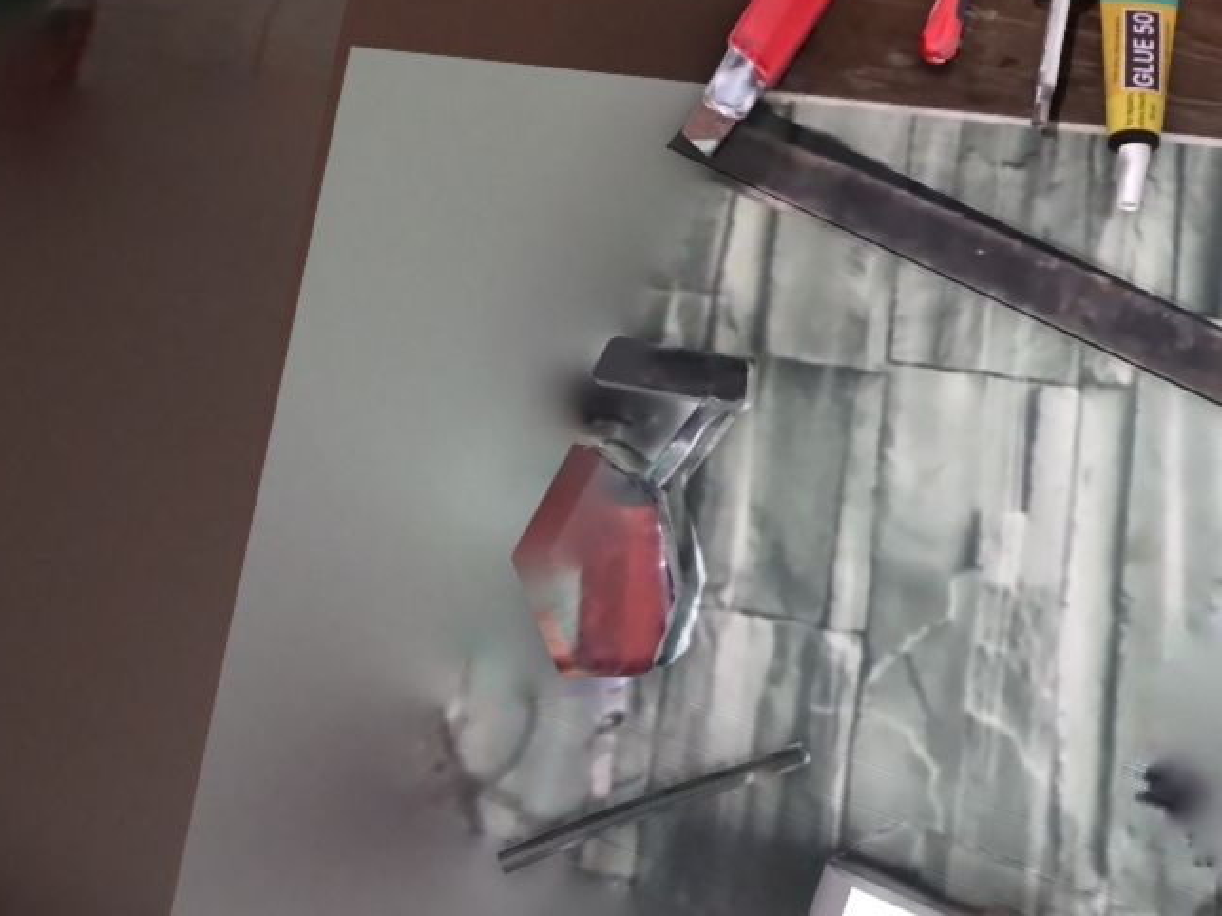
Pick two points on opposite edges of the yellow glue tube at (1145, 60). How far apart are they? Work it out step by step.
True size ≈ 2.6 cm
Edges: (1104, 60), (1170, 60)
Apparent size = 1170 − 1104 = 66 px
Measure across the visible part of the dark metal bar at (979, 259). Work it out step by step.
True size ≈ 3.1 cm
Edges: (967, 286), (998, 220)
Apparent size = √((998 − 967)² + (286 − 220)²) = 73 px
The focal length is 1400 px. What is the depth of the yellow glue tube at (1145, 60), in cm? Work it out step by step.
Depth = focal length × true size / apparent size = 1400 × 2.6 / 66 = 55.2 cm
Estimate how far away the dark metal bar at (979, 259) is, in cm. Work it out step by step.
Depth = focal length × true size / apparent size = 1400 × 3.1 / 73 = 59.5 cm
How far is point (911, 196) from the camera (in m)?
0.58
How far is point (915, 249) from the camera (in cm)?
57.2
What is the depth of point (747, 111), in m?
0.59
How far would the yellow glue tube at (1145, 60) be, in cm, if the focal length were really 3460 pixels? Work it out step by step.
Depth = focal length × true size / apparent size = 3460 × 2.6 / 66 = 136.3 cm
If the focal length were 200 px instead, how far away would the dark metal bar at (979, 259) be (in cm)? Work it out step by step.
Depth = focal length × true size / apparent size = 200 × 3.1 / 73 = 8.5 cm
